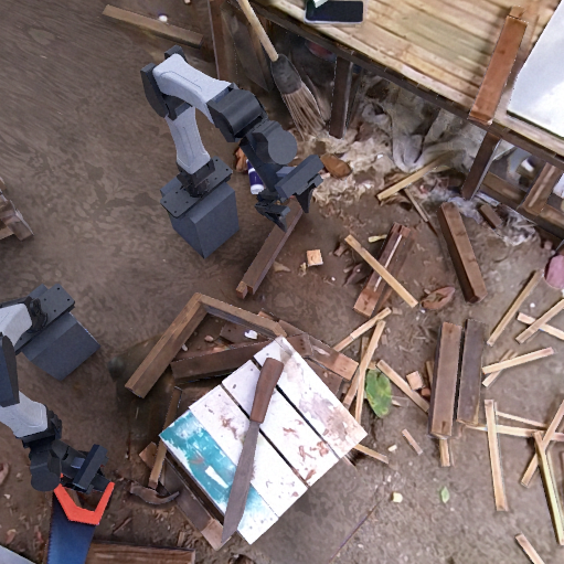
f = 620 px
Of the two, the hammer at 144,495 and the crumpled debris at 363,120, which one is farther back?
Answer: The crumpled debris.
Depth-wise, which is further back, the hand saw at 70,522 or the wooden slat at 489,415?
Answer: The wooden slat.
Tell me the distance between the camera and the point at 236,190.
Answer: About 1.9 meters.
what is distance of the phone at 340,16 to the camera
Answer: About 1.6 meters.
